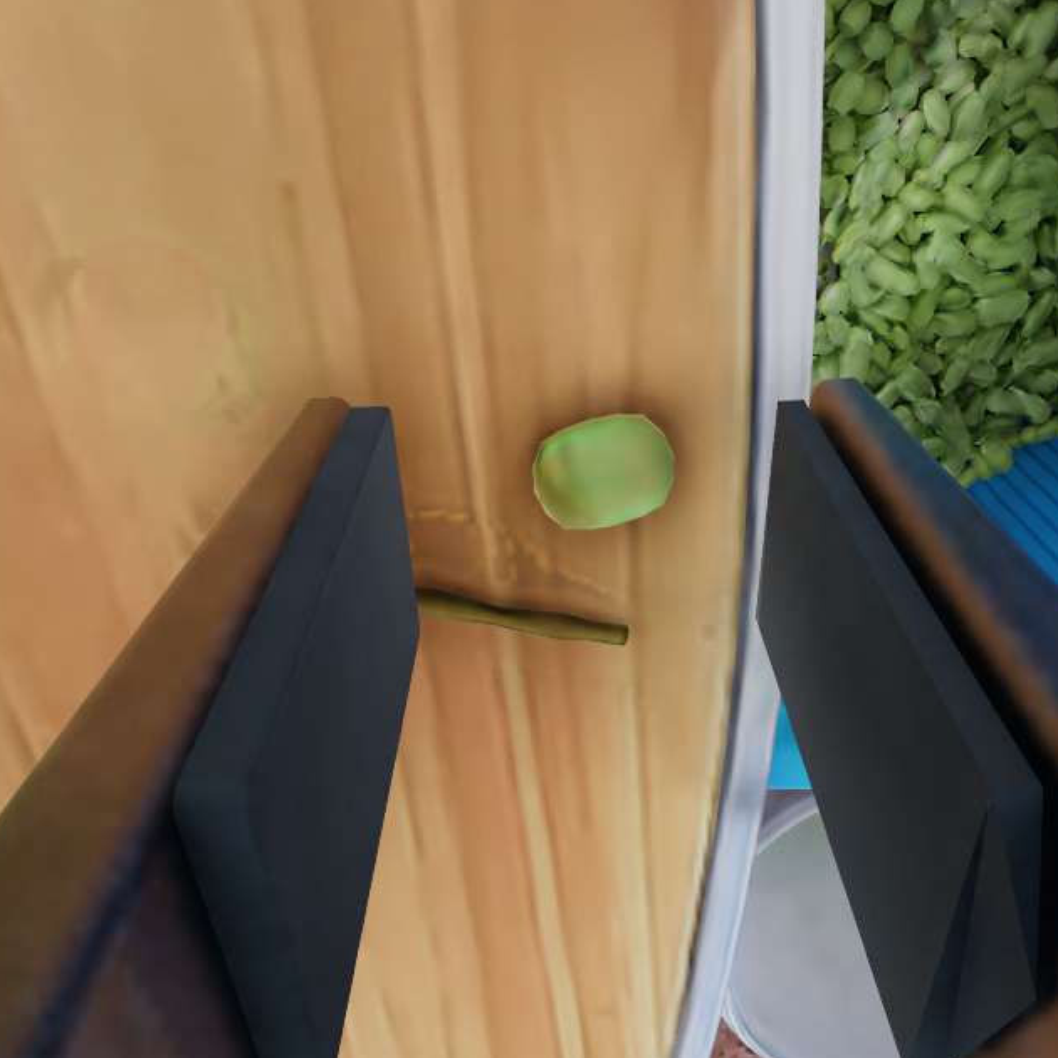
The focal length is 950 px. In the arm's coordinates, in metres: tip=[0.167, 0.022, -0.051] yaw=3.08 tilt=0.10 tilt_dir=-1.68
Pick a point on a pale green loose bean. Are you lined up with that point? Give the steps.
Pale green loose bean: pixel (598, 450)
Going straight down, the gripper lands at: (579, 476)
Error right in the image ≈ 0.002 m
Error up in the image ≈ 0.002 m
Image right, in the arm's axes = (cos(yaw), sin(yaw)) = (cos(3.08), sin(3.08)) = (-0.998, 0.062)
Image up, in the arm's axes = (-sin(yaw), cos(yaw)) = (-0.062, -0.998)
Move = error right · image right + error up · image up = 0.002 · (-0.998, 0.062) + 0.002 · (-0.062, -0.998) = (-0.002, -0.002) m
Target = tip + move = (0.167, 0.022) + (-0.002, -0.002) = (0.165, 0.020) m
Distance to move = √((-0.002)² + (-0.002)²) = 0.003 m
Lined up (within 0.02 m)? 0.003 < 0.02, so yes
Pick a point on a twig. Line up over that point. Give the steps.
Twig: pixel (549, 623)
Going straight down, the gripper lands at: (579, 476)
Error right in the image ≈ -0.003 m
Error up in the image ≈ -0.018 m
Image right, in the arm's axes = (cos(yaw), sin(yaw)) = (cos(3.08), sin(3.08)) = (-0.998, 0.062)
Image up, in the arm's axes = (-sin(yaw), cos(yaw)) = (-0.062, -0.998)
Move = error right · image right + error up · image up = -0.003 · (-0.998, 0.062) + (-0.018) · (-0.062, -0.998) = (0.004, 0.018) m
Target = tip + move = (0.167, 0.022) + (0.004, 0.018) = (0.171, 0.040) m
Distance to move = √(0.004² + 0.018²) = 0.018 m
Lined up to begin with (within 0.02 m)? 0.018 < 0.02, so yes
